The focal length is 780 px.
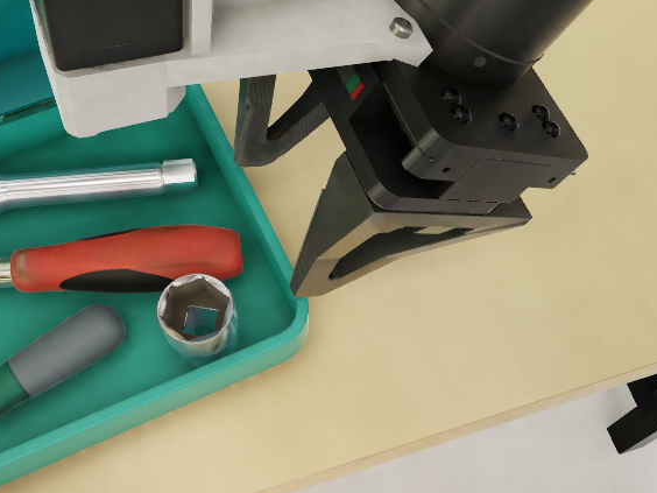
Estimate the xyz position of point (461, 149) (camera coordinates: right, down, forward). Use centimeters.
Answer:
(3.2, -2.3, 19.0)

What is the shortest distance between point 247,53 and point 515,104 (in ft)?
0.260

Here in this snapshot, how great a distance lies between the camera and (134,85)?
7.17 inches

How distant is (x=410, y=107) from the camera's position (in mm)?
191

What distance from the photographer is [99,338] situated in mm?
329

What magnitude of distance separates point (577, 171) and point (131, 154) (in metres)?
0.227

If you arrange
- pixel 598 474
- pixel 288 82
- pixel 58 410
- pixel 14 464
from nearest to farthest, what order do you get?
pixel 14 464, pixel 58 410, pixel 288 82, pixel 598 474

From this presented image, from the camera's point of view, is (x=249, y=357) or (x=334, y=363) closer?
(x=249, y=357)

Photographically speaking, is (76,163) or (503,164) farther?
(76,163)

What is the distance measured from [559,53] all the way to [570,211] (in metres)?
0.102

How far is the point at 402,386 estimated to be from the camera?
1.139ft

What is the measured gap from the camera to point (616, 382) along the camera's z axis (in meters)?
0.366

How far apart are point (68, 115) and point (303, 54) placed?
0.057 metres

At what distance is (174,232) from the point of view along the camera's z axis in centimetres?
35.1

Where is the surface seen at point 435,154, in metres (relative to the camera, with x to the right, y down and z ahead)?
(0.026, -0.022, 0.189)

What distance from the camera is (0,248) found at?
0.368m

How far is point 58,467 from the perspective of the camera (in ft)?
1.069
